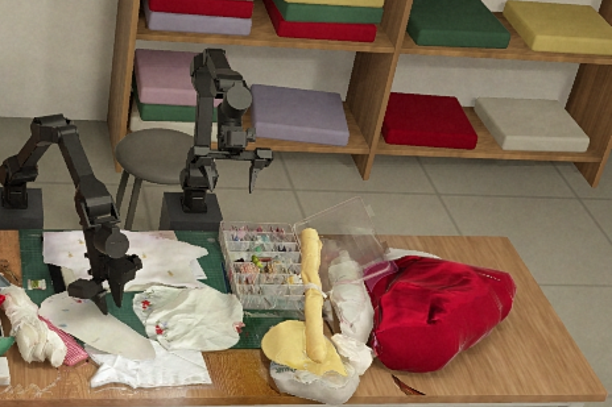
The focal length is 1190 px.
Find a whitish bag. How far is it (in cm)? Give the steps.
Position in the image: (323, 389)
Endpoints: (270, 364), (355, 387)
Size in pixels = sqrt((355 - 270)^2 + (387 - 364)^2) = 88 px
Actual size: about 18.9 cm
Distance = focal length * actual size / size in pixels = 1190 * 18.9 / 88 = 255.6 cm
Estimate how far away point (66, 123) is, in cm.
270.3
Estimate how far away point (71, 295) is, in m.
2.57
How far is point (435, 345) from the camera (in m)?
2.58
